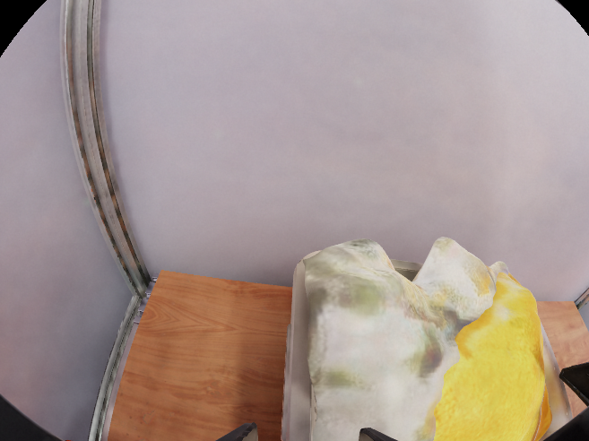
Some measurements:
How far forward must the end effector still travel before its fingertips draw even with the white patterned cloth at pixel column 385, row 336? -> about 0.038 meters
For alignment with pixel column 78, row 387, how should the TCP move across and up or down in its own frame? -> 0.282 meters left; 0.103 meters down
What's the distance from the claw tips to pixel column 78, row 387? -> about 0.307 meters
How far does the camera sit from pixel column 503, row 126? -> about 0.179 meters
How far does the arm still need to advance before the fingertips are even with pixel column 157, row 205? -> about 0.192 meters
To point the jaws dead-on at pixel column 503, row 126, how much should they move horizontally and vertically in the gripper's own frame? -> 0.212 meters right; 0.191 meters up
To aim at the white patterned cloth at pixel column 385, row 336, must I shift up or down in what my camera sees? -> up
